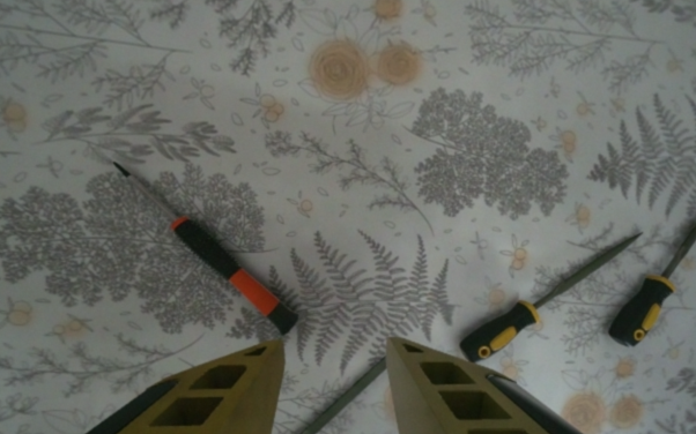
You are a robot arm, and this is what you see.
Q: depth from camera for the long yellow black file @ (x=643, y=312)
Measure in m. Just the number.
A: 0.168
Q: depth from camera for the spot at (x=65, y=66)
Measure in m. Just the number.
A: 0.120
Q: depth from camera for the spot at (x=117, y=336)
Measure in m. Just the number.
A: 0.127
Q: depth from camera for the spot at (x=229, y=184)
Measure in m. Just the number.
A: 0.135
